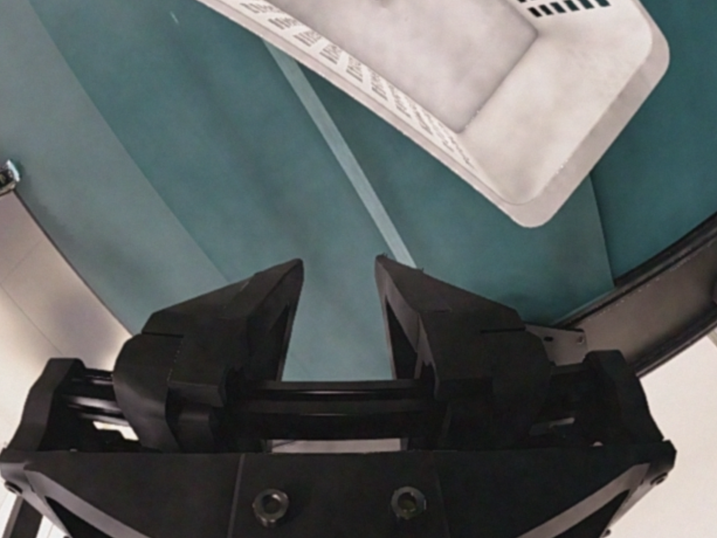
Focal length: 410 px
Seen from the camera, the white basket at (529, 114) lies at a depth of 23.2 cm.
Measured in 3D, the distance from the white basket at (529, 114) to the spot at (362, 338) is 25.8 cm.
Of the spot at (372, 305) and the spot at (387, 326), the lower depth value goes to the spot at (387, 326).
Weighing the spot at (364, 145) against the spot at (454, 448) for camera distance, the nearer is the spot at (454, 448).
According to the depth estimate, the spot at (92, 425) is 8.8 cm from the camera.
